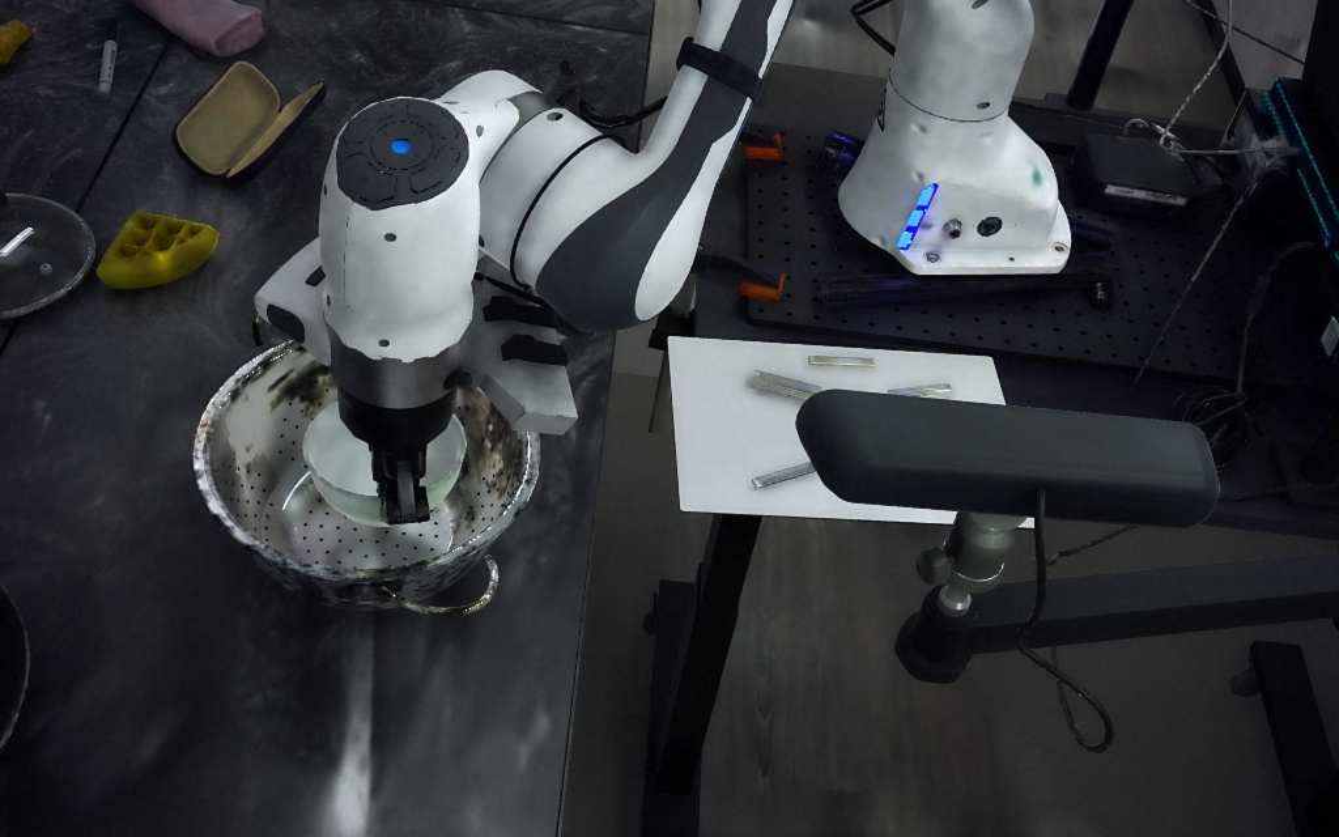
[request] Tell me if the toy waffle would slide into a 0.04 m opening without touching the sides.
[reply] Nope.
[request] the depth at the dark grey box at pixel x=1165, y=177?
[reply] 1.5 m.
